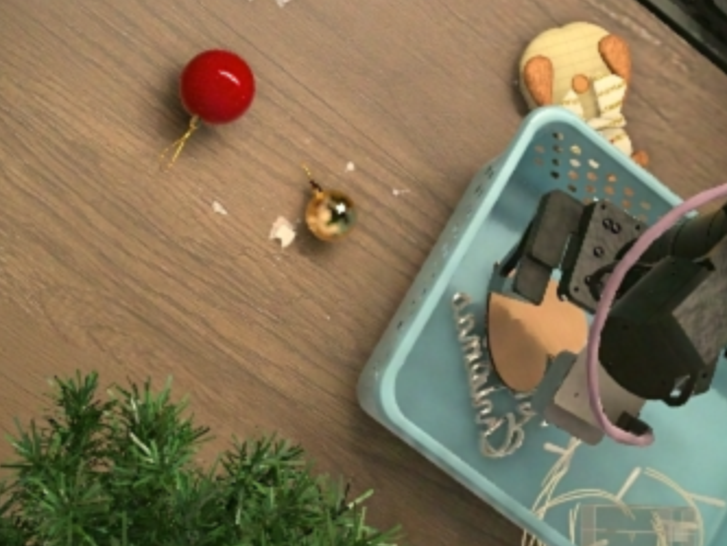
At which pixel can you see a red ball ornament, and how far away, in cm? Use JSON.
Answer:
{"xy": [210, 92], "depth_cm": 222.4}

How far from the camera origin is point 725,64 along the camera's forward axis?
95.88 inches

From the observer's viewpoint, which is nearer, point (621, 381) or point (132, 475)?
point (132, 475)

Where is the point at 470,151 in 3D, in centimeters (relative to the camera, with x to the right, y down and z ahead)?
(6.5, -7.3, 234.7)

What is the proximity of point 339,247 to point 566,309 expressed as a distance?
15.6 centimetres

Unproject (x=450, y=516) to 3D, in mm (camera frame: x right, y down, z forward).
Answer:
(52, 146, 2326)

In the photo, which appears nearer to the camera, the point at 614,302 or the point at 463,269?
the point at 614,302

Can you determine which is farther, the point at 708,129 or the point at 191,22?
the point at 708,129

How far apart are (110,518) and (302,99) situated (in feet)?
1.421

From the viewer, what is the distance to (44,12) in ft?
7.288

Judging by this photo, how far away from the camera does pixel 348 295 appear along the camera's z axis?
7.554 feet

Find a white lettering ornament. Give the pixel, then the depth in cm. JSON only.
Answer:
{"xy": [516, 426], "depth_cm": 234.3}

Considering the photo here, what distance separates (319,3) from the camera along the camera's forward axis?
7.563 ft

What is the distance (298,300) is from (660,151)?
0.888 ft

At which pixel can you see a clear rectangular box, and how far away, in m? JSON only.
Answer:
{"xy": [651, 533], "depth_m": 2.369}

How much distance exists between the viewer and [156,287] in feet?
7.362

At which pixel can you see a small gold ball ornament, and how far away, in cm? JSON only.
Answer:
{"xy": [332, 212], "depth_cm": 227.0}

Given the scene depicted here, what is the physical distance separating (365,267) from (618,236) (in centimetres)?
16.0

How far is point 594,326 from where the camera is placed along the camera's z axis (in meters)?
2.047

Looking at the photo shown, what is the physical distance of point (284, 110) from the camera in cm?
229.0

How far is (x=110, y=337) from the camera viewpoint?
222.9cm
